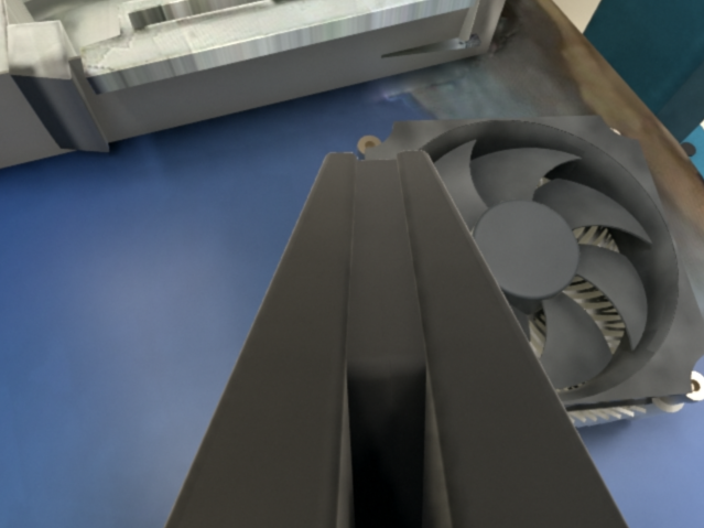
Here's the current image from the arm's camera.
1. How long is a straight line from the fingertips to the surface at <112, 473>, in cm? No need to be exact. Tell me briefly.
Straight-line range from the fingertips to the surface at <112, 473>: 12cm.
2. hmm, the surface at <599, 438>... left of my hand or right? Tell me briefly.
The surface at <599, 438> is positioned to the gripper's right.
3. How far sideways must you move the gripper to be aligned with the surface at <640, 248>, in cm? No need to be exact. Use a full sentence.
To be in line with the surface at <640, 248>, the fingertips should slide 8cm to the right.
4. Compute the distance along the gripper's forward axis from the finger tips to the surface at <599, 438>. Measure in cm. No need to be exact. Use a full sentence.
Looking down the gripper's axis, the fingertips are behind the surface at <599, 438> by 5cm.
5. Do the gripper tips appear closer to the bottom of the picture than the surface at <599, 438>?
No.
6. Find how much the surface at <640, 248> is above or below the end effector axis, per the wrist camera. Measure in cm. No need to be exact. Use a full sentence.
In the gripper's frame, the surface at <640, 248> sits relative to its pointing line, up or down, at 4cm down.
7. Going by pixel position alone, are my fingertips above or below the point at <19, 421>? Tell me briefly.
The fingertips appear above the point at <19, 421> in the camera image.
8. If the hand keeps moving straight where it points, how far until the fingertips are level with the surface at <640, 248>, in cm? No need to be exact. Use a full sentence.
To be level with the surface at <640, 248>, the gripper must still advance 6cm.
